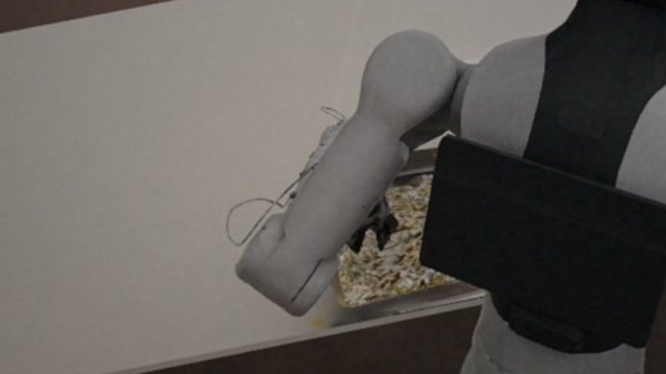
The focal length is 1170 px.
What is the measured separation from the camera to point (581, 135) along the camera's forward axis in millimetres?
1271

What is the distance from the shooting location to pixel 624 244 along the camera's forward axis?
1241mm

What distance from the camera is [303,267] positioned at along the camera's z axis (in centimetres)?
146.9

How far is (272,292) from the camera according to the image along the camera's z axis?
1.49m

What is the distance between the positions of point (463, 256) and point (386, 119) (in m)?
0.21

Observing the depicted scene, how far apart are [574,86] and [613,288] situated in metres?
0.22

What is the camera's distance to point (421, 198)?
2.08 metres

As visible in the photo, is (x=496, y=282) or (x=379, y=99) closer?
(x=496, y=282)

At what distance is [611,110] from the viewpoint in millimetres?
1256

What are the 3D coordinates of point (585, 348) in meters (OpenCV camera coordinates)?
(0.316, 0.203, 1.482)

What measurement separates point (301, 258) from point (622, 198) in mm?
424

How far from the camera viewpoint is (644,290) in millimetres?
1251

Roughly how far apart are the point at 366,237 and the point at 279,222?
1.815 feet

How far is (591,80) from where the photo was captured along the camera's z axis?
1261 mm

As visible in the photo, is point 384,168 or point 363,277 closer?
point 384,168

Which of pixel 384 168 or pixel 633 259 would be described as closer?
pixel 633 259

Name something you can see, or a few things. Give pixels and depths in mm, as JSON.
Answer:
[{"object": "large grey tray", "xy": [340, 298], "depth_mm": 1936}]

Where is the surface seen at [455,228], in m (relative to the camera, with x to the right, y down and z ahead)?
(0.139, 0.047, 1.335)
